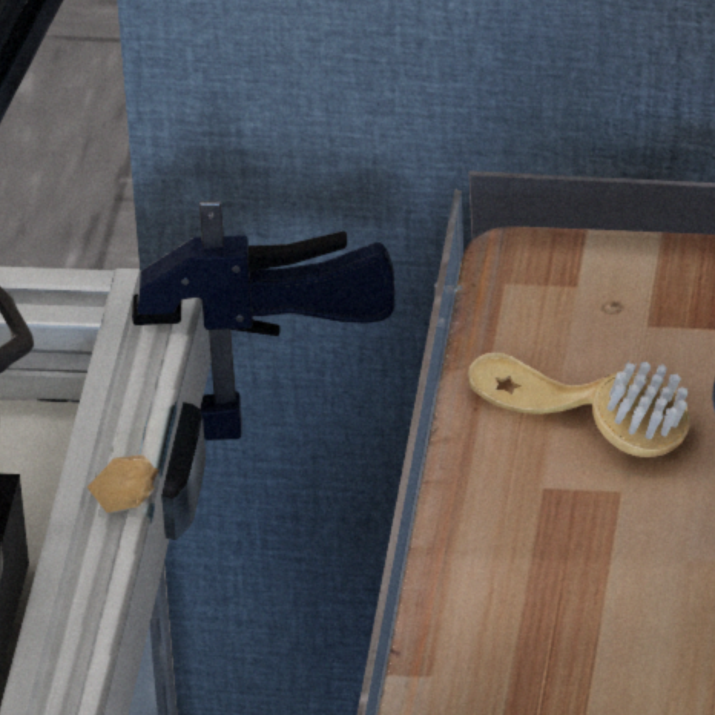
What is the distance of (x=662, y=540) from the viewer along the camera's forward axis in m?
2.305

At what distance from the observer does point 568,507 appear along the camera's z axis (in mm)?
2325

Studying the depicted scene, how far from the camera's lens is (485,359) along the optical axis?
2390 mm

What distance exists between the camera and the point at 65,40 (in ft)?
11.537

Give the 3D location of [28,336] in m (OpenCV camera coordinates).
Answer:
(-0.125, -0.008, 2.275)

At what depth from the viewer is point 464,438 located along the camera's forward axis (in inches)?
93.00

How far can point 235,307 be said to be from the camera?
2.445 metres

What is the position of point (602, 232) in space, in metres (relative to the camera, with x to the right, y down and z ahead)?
(0.101, -0.051, 2.467)

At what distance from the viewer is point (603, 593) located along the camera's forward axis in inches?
89.85

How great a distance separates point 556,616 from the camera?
2.273 m

